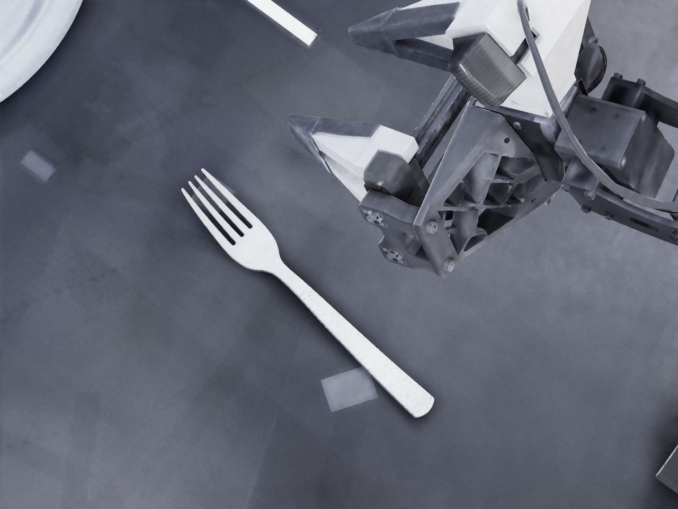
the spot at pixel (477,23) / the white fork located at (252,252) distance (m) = 0.4
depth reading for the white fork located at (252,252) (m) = 1.3
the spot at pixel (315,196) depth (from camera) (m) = 1.4
